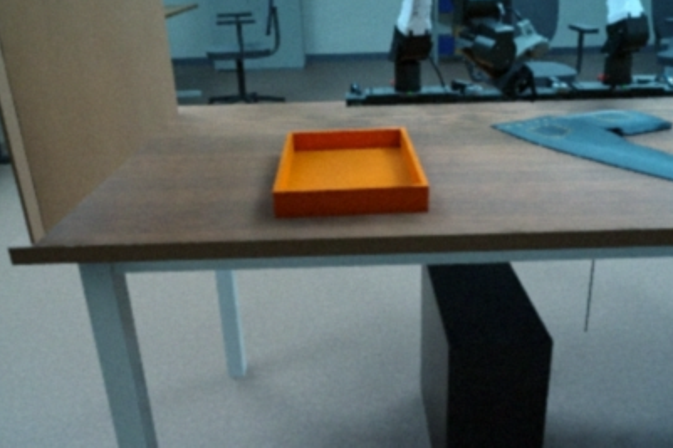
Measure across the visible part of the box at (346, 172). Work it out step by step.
Physical span ≈ 20.9 cm
Edge pixels: (277, 175), (422, 169)
Span in pixels = √((422 − 277)² + (175 − 169)²) = 145 px
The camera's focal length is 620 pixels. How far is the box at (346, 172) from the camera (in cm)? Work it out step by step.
Distance = focal length × physical span ÷ span in pixels = 620 × 20.9 ÷ 145 = 89.4 cm
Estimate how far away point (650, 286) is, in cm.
212.3
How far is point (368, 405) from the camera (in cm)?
159.8
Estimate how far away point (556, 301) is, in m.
2.048
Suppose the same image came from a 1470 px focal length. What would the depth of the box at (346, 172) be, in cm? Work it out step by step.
Distance = focal length × physical span ÷ span in pixels = 1470 × 20.9 ÷ 145 = 211.9 cm
